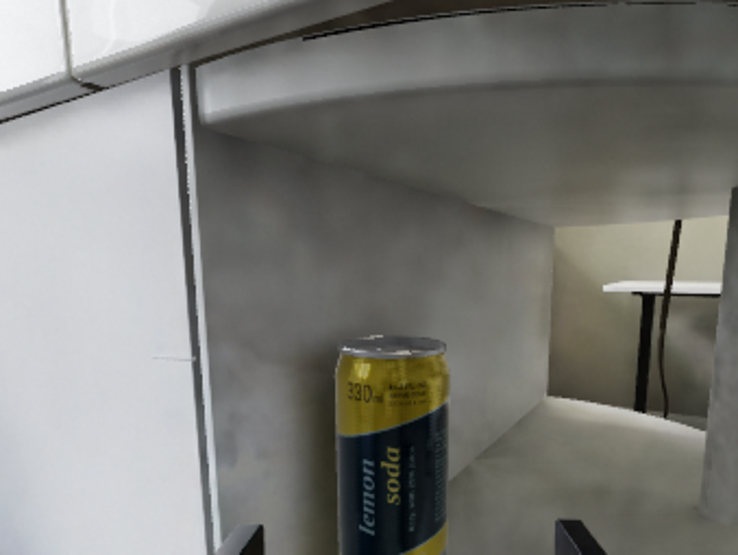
When you look at this photo, can you tell me which of the two, pixel <523, 353> or the yellow can near <410, 473>, is positioned farther away from the camera that took it? Tell me briefly. That would be pixel <523, 353>.
Checking: how far is pixel <81, 284> from my camera right now, in centimeters? Tell me briefly. It's about 25.6 cm away.
Give me the range from the camera to pixel <715, 508>. Measure in centimeters. Tell me briefly. The depth is 30.4 cm.
Report the depth value at pixel <510, 7>. Measure in centimeters. Tell me briefly. Its depth is about 15.0 cm.
Distance from camera to pixel <671, 138>: does it exceed 9 cm? (yes/no) yes
Pixel <397, 534> or pixel <392, 303>, farther from camera? Tell me briefly. The farther one is pixel <392, 303>.
Could you work out the distance between pixel <392, 303> and the yellow can near <410, 473>, in centimeters? Tell me briefly. My estimate is 12.9 cm.
